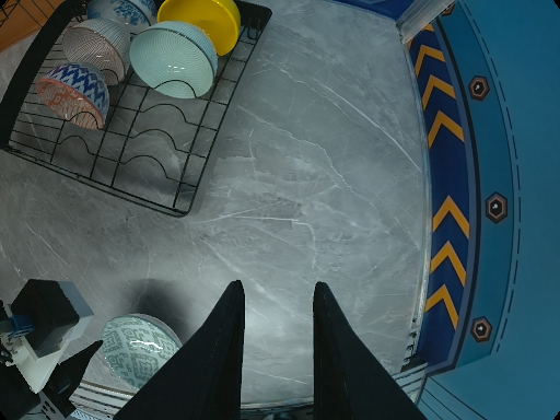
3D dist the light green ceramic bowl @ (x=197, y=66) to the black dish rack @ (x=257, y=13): 11.0 centimeters
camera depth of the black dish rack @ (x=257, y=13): 24.1 centimeters
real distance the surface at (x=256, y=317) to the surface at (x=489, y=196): 39.1 centimeters
